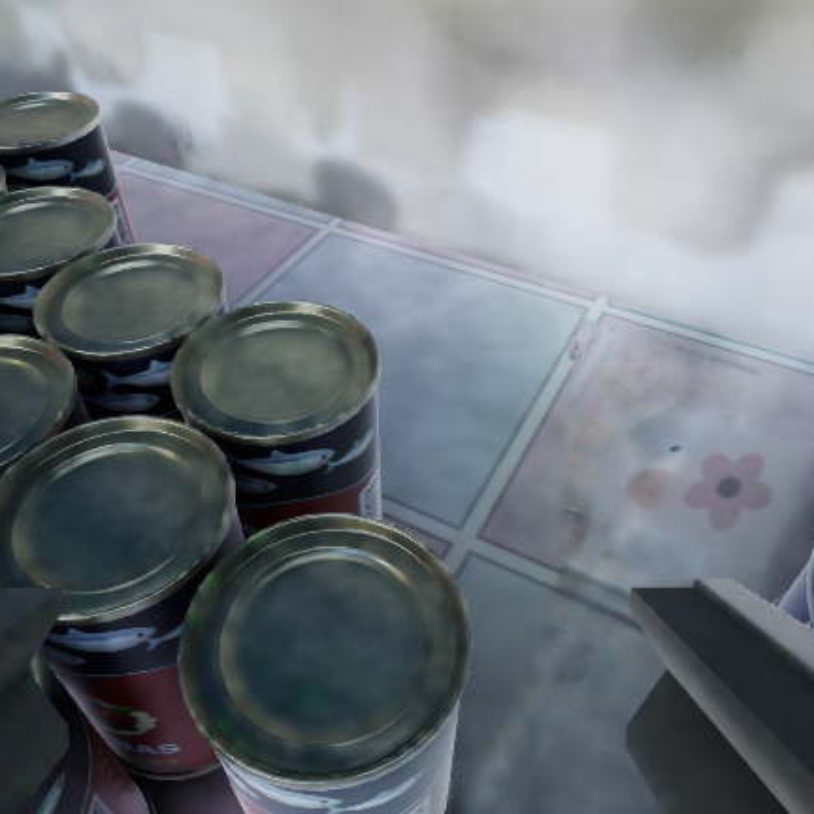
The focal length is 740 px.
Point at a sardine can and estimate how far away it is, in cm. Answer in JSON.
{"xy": [338, 626], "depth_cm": 14.3}
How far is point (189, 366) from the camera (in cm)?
19.7
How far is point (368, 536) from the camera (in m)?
0.16
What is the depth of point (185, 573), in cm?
14.7
